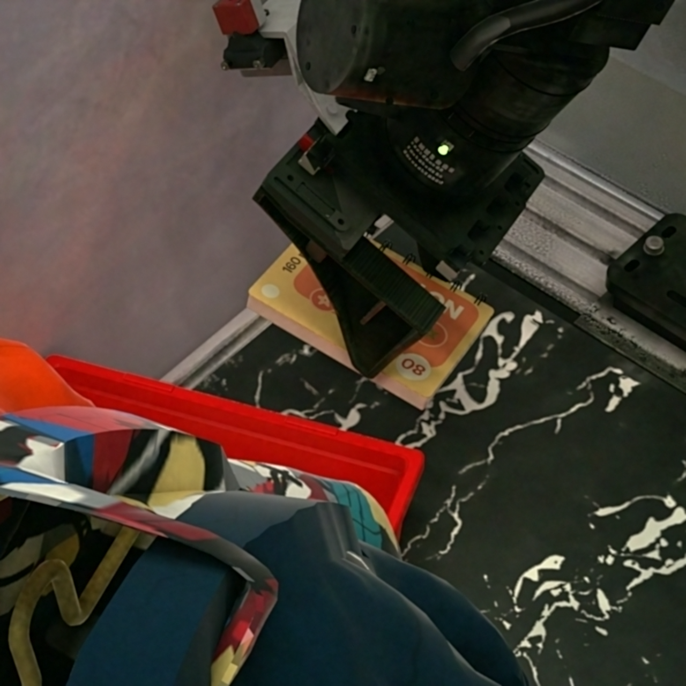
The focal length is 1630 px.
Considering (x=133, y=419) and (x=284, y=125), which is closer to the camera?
(x=133, y=419)

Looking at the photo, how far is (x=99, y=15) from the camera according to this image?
2.419 feet

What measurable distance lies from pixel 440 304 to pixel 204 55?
18.7 centimetres

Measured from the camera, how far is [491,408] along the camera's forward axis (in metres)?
0.903

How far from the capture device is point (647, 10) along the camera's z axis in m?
0.625

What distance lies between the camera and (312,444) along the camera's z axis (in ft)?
2.688

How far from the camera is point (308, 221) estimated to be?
72.4 centimetres

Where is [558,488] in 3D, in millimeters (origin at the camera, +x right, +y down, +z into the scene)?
(115, 78, 866)

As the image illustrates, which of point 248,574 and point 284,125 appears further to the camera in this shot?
point 284,125

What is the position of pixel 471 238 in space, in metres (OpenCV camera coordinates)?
(0.059, -0.048, 0.746)

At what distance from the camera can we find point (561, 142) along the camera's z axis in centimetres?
103.7

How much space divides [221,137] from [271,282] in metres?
0.097

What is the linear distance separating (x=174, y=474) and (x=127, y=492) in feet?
0.062

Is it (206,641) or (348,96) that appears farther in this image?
(348,96)

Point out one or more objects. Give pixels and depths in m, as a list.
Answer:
- yellow hanger [62,580]: 0.392 m

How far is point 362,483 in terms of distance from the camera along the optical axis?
825 millimetres

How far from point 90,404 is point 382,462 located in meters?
0.277

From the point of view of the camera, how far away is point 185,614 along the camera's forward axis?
298 mm
